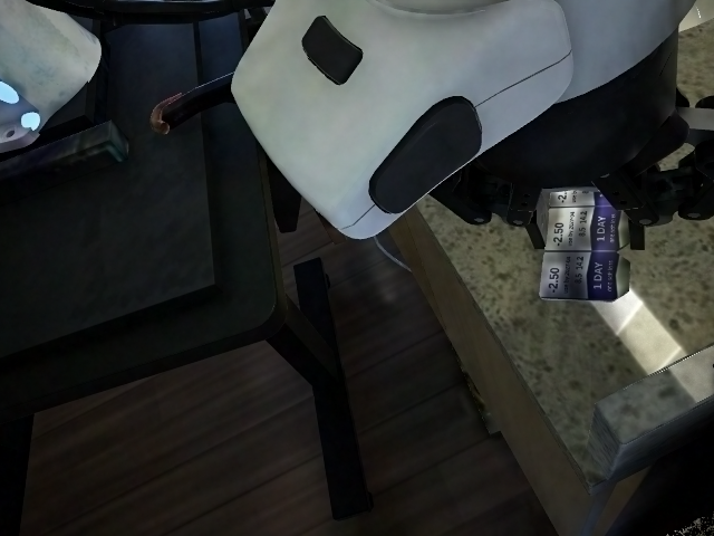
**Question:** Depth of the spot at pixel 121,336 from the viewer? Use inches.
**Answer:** ~17.3 inches

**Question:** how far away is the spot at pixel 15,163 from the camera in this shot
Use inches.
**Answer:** ~20.5 inches

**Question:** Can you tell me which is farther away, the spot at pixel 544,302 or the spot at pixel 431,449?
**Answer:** the spot at pixel 431,449

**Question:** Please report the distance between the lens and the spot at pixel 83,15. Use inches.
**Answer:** ~10.0 inches

